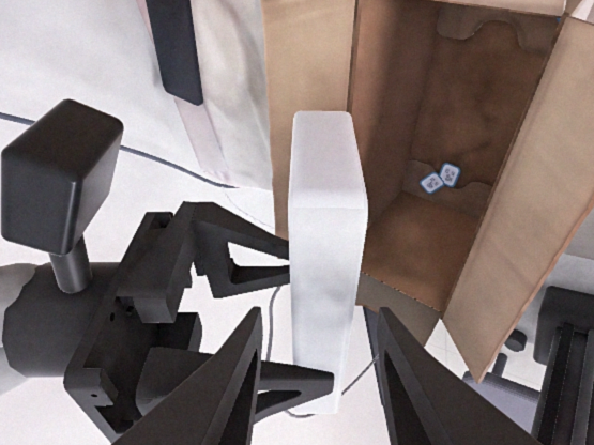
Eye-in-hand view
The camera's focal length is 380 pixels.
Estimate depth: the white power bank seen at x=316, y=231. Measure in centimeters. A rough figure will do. 11 cm.
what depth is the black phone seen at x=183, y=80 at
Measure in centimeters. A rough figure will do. 54 cm.
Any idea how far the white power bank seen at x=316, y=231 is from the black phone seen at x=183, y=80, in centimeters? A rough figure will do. 50 cm.
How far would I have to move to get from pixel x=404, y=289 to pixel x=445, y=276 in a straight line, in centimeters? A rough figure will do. 4 cm.
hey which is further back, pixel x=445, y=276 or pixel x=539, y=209 Pixel x=445, y=276.
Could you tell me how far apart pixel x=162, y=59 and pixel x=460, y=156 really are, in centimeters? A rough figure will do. 43 cm.
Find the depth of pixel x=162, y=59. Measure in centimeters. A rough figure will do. 54 cm.
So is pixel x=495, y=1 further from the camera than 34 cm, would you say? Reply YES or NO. NO.
